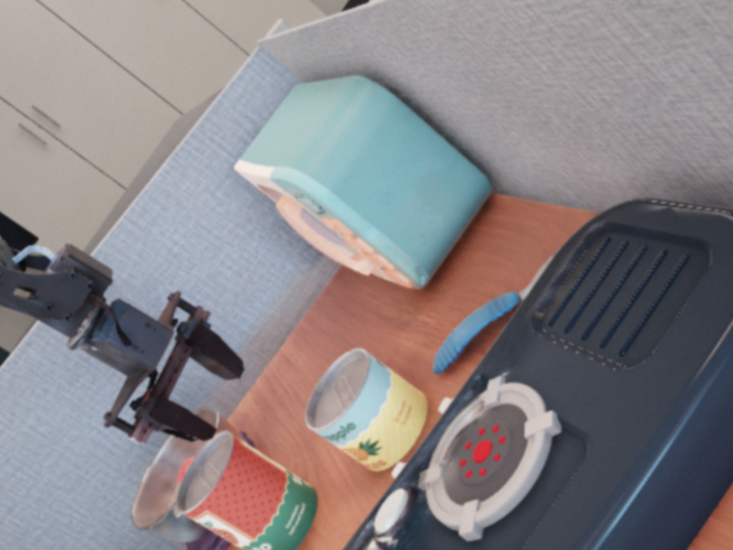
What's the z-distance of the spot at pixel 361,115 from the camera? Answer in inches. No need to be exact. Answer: ~26 inches
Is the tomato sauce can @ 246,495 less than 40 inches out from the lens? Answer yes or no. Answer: yes
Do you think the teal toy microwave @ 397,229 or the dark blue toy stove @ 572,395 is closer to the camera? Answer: the dark blue toy stove
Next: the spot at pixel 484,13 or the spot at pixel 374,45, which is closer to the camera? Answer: the spot at pixel 484,13
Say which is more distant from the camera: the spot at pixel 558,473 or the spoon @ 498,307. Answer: the spoon @ 498,307
